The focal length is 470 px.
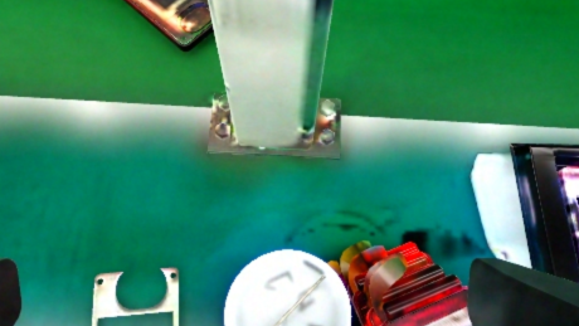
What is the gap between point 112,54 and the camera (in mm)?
348

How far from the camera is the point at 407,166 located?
319 millimetres

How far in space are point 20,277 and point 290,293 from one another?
16.6 cm

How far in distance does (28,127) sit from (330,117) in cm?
20.5

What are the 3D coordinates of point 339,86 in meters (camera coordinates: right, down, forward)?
(0.036, -0.056, 0.344)

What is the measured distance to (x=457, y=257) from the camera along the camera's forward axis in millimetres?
297

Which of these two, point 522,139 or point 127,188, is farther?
point 522,139

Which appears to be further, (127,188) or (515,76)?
(515,76)

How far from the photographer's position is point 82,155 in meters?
0.316

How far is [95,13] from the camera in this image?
0.361 meters

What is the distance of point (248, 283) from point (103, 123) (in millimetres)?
158

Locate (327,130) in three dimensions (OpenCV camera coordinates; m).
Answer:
(0.026, -0.022, 0.318)

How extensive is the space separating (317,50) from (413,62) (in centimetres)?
16.3

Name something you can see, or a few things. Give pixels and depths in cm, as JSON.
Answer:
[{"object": "white post", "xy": [256, 39], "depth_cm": 20.8}, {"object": "white pot", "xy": [264, 296], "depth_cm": 25.0}]

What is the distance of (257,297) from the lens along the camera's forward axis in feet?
0.818

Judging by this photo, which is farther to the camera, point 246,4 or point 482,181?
point 482,181

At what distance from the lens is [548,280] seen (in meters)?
0.065

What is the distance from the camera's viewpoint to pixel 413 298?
23.6cm
